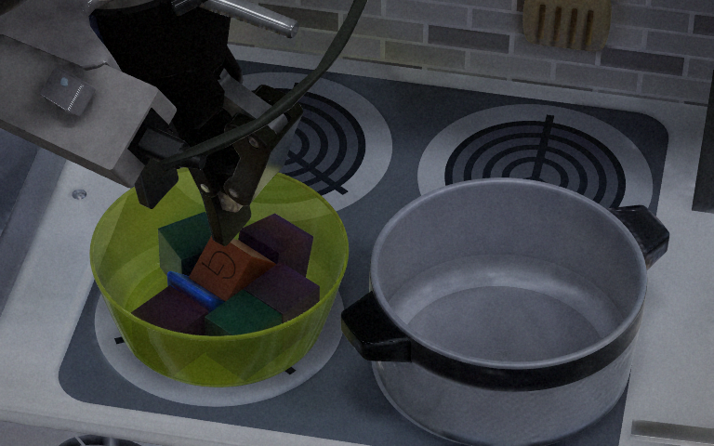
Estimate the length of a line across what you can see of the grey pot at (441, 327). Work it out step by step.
Real size ≈ 12.5 cm
Edge pixels: (370, 269), (634, 349)
Size in the image = sqrt((634 - 370)^2 + (349 - 269)^2) = 276 px
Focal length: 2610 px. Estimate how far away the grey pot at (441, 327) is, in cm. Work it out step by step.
Distance = focal length * real size / size in the image = 2610 * 12.5 / 276 = 118.2 cm
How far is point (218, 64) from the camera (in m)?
1.073
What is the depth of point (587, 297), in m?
1.236
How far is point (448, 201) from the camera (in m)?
1.216
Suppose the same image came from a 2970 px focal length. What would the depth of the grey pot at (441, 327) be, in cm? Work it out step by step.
Distance = focal length * real size / size in the image = 2970 * 12.5 / 276 = 134.5 cm
